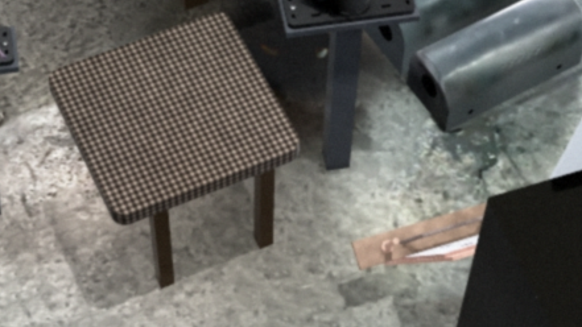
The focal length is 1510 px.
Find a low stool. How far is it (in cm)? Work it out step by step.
Location: (194, 112)
Endpoints: (97, 188), (278, 101)
Apparent size = sqrt((278 - 97)^2 + (188 - 101)^2) = 201 px
Physical size ≈ 31.9 cm
Distance from the camera = focal length * physical size / apparent size = 1510 * 31.9 / 201 = 239.6 cm
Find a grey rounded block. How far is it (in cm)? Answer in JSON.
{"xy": [544, 41], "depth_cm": 270.9}
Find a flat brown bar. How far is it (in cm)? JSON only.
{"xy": [445, 232], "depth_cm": 245.0}
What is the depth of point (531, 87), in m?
2.790
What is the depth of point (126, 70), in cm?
240.5
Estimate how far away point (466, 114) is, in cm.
272.8
